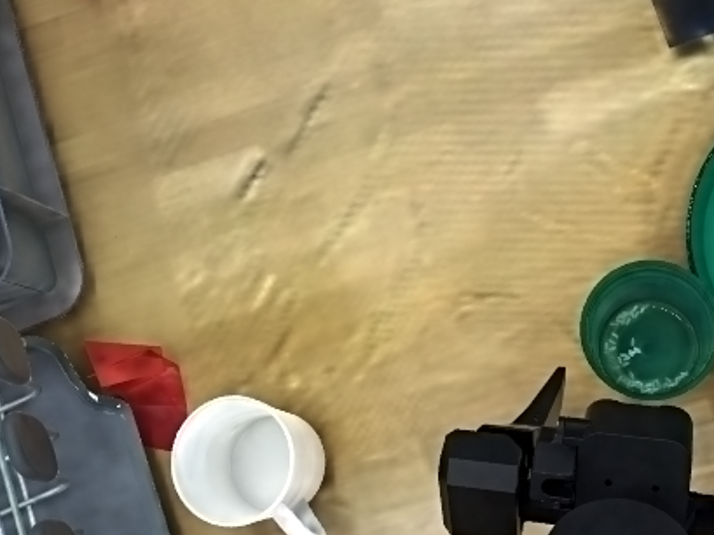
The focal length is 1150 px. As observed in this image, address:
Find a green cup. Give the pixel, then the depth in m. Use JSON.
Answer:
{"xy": [629, 317], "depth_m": 0.688}

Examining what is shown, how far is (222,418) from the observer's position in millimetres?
691

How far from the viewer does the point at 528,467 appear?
575mm

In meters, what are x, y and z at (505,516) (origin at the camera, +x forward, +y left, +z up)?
(0.555, -0.072, -0.121)

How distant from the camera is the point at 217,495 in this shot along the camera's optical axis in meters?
0.69

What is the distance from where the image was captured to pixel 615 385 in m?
0.61

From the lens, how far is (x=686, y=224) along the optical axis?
66.3 cm

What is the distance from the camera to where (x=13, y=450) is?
24.47 inches

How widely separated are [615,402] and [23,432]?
1.063ft

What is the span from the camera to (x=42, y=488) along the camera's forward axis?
73.8 centimetres

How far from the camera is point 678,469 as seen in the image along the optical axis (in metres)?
0.48

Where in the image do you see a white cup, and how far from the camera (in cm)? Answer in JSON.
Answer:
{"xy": [215, 455], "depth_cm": 70.9}

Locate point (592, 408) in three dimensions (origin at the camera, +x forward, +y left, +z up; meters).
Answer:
(0.504, -0.105, -0.062)
